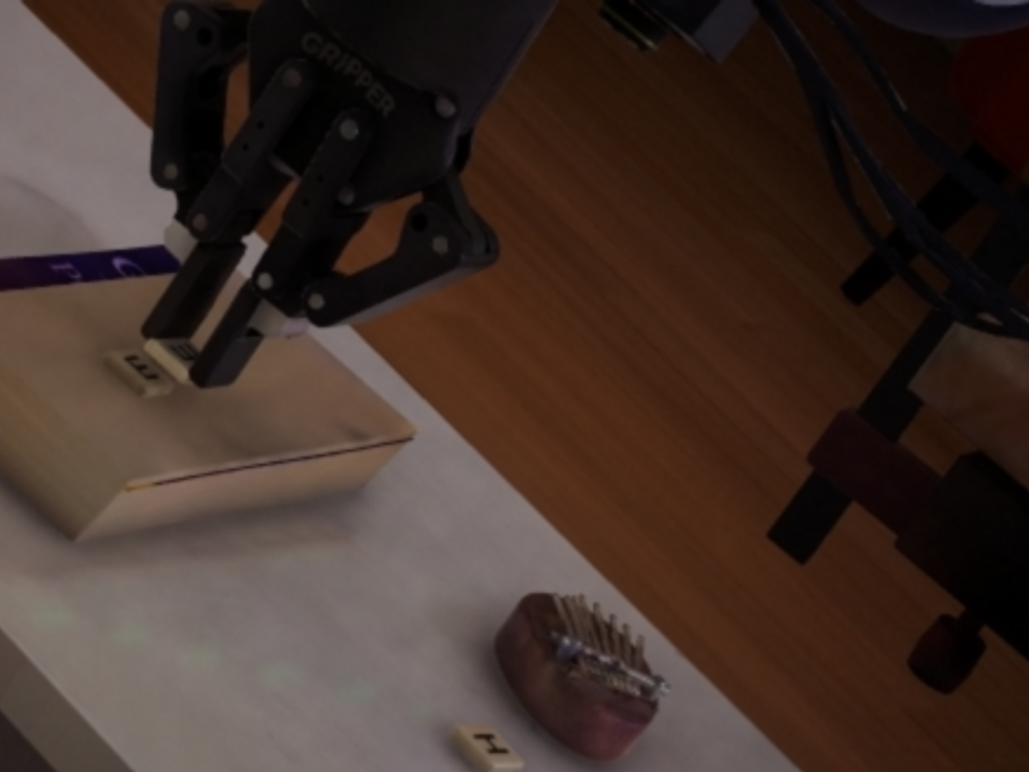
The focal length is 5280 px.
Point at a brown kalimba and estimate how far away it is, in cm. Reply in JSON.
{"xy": [589, 697], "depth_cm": 169.4}
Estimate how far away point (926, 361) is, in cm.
194.7
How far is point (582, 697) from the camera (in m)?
1.693
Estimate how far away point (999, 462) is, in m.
1.937
